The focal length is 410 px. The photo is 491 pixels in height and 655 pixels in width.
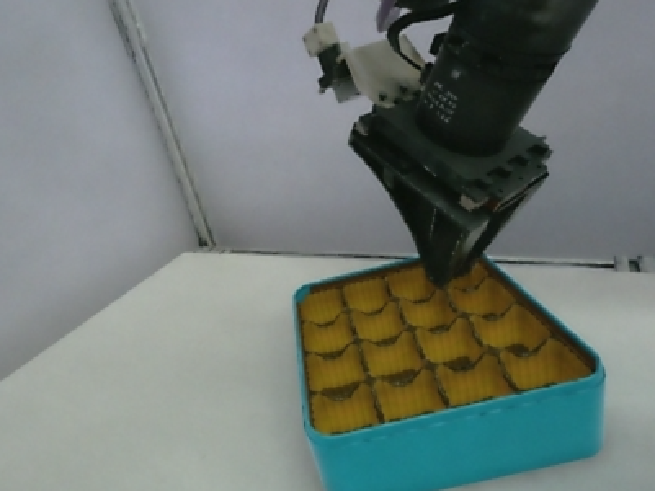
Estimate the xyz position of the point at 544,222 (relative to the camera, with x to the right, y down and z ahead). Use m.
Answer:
(0.265, -0.030, 0.538)

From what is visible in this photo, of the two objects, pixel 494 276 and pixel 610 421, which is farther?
pixel 494 276

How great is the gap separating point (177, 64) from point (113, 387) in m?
0.503

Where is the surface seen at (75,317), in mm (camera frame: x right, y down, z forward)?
(-382, 108, 598)

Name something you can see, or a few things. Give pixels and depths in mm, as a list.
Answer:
- blue box (471,446): 261 mm

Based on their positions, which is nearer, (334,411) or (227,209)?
(334,411)

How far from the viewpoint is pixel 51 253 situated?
56.0 cm

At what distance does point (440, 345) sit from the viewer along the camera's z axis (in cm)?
34.2

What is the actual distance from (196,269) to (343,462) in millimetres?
455

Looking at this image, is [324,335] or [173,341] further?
[173,341]

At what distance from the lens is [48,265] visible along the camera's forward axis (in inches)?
21.94

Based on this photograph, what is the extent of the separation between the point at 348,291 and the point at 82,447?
0.913 feet

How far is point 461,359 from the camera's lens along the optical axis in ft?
1.144

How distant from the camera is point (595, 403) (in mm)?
259

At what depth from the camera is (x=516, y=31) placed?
18.5 cm

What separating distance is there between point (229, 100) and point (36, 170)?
11.77 inches

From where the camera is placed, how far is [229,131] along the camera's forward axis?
0.668 meters

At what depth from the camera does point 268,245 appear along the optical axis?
756 millimetres
